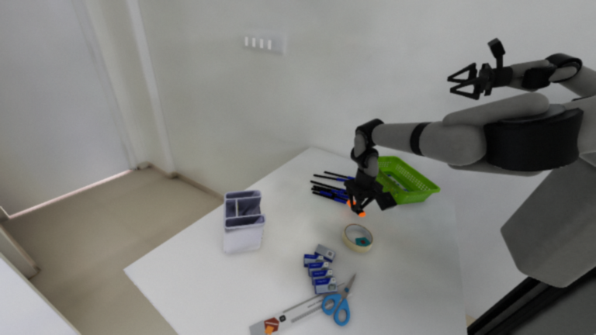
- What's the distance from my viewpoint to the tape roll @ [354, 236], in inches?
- 23.5 inches
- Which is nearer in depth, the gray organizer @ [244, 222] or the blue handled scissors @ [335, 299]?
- The blue handled scissors
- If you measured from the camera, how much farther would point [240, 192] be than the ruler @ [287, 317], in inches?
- 6.9 inches
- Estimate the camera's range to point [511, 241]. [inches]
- 21.8 inches
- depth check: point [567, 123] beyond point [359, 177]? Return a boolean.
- False
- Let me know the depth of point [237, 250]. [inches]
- 21.0 inches
